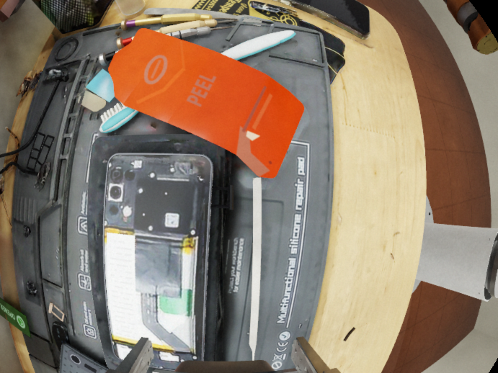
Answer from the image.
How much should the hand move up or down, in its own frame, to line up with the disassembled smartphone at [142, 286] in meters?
up 0.032
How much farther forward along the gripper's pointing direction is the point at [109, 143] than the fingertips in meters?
0.033
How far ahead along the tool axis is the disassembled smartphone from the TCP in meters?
0.028
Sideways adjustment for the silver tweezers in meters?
right 0.026
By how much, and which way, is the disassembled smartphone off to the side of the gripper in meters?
left 0.055
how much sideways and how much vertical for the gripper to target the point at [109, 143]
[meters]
left 0.084, then up 0.134
